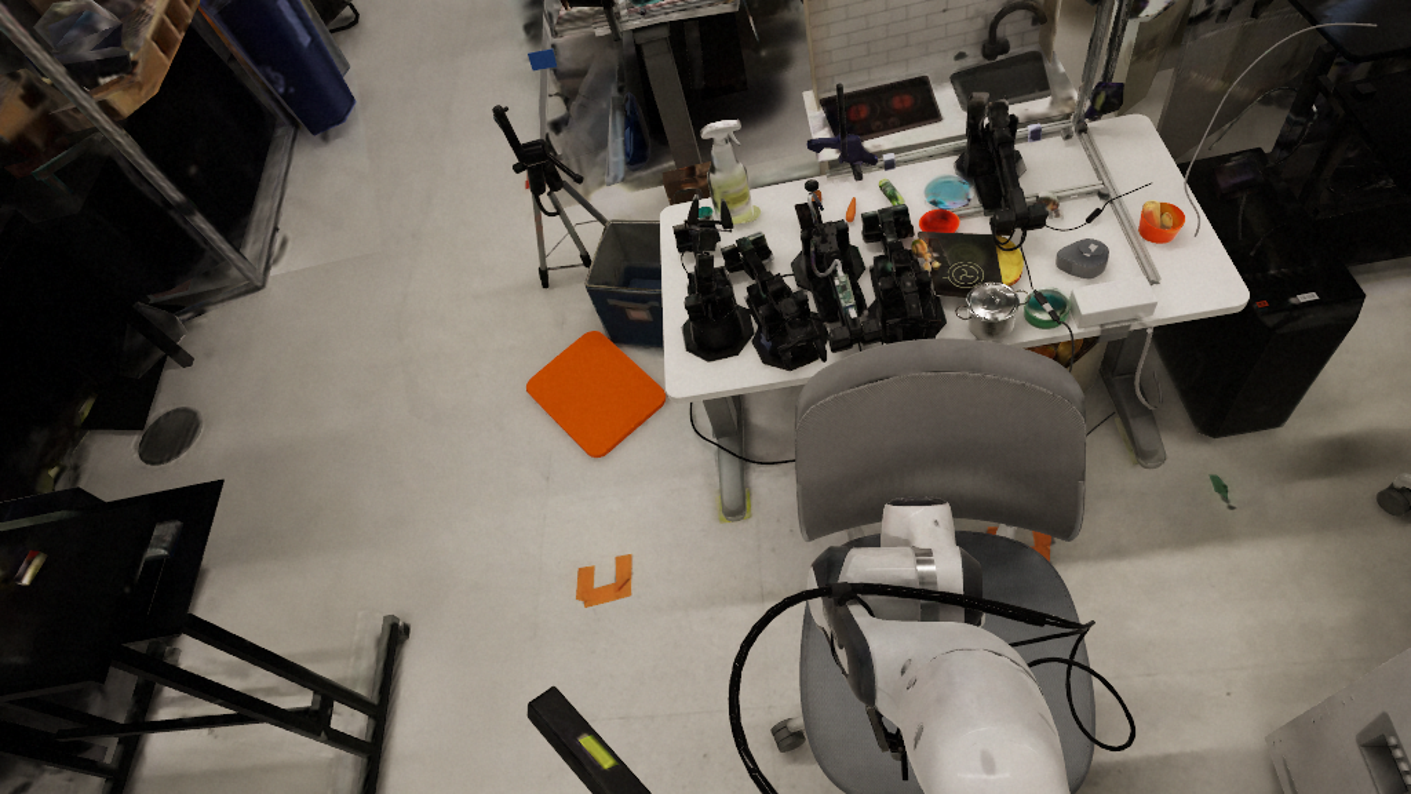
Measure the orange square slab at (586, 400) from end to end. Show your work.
True size ≈ 31.3 cm
Opposite edges: (560, 426), (631, 358)
Size in the image = √((631 − 560)² + (426 − 358)²) = 98 px
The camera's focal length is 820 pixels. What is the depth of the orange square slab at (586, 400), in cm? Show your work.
Distance = focal length × true size ÷ size in the image = 820 × 31.3 ÷ 98 = 261.9 cm
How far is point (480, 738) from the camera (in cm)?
208.3
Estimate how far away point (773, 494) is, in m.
2.294
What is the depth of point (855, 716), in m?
1.401
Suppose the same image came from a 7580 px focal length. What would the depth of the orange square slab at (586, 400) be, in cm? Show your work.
Distance = focal length × true size ÷ size in the image = 7580 × 31.3 ÷ 98 = 2421.0 cm
